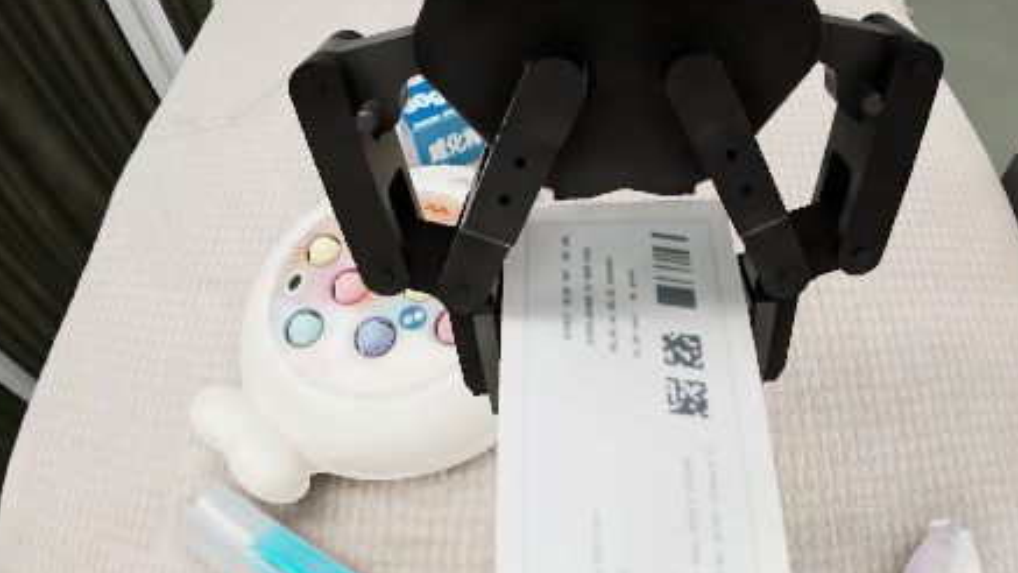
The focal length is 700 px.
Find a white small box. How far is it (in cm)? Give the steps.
Pixel: (595, 397)
Opposite edges: (498, 458), (773, 449)
Size in pixels = √((773 − 498)² + (458 − 449)²) = 275 px
Physical size ≈ 6.1 cm
Depth = focal length × physical size / size in pixels = 700 × 6.1 / 275 = 15.5 cm
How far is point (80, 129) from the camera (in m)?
0.837
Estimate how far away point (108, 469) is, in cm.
37.5
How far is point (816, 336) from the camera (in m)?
0.417
